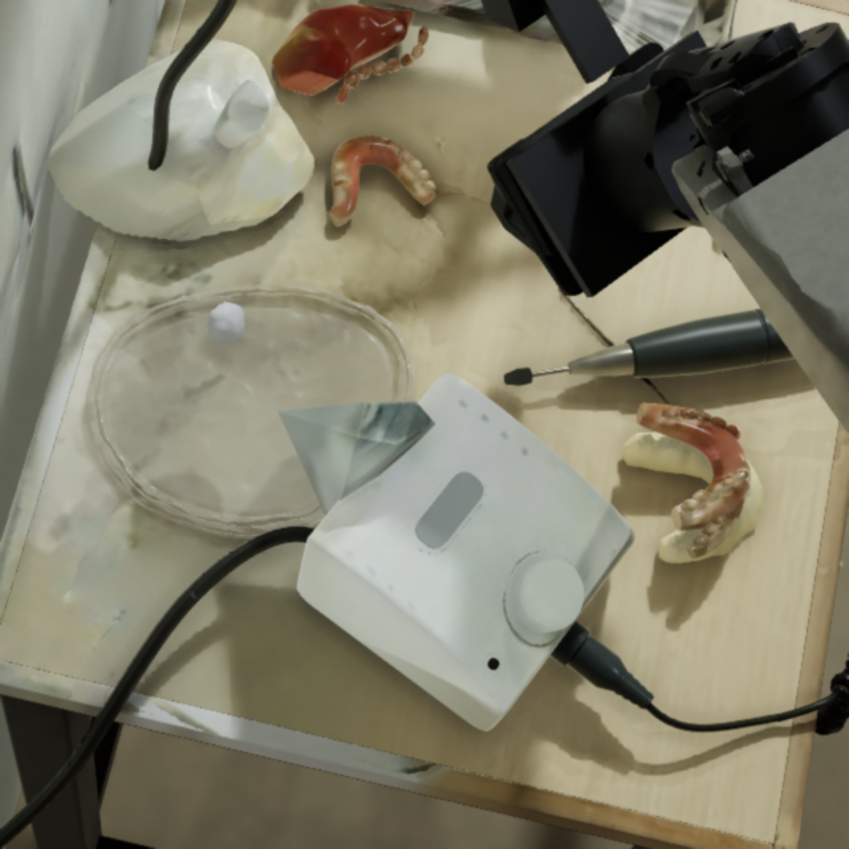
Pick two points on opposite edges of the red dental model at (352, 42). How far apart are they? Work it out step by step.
True size ≈ 7.4 cm
Edge pixels: (280, 83), (410, 10)
Size in pixels = √((410 - 280)² + (83 - 10)²) = 149 px
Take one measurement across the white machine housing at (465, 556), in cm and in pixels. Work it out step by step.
True size ≈ 15.8 cm
Edge pixels: (444, 373), (485, 730)
Size in pixels = √((485 - 444)² + (730 - 373)²) = 359 px
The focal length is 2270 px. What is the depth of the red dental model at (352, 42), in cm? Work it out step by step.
Distance from the camera = focal length · true size / size in pixels = 2270 · 7.4 / 149 = 112.7 cm
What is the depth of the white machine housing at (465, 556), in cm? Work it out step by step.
Distance from the camera = focal length · true size / size in pixels = 2270 · 15.8 / 359 = 99.9 cm
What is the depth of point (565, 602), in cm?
97.9
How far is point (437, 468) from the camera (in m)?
0.98
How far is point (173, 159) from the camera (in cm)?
106.1
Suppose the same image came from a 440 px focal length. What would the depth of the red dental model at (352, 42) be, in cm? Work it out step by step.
Distance from the camera = focal length · true size / size in pixels = 440 · 7.4 / 149 = 21.9 cm
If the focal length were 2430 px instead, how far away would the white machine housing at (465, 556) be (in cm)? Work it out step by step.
Distance from the camera = focal length · true size / size in pixels = 2430 · 15.8 / 359 = 106.9 cm
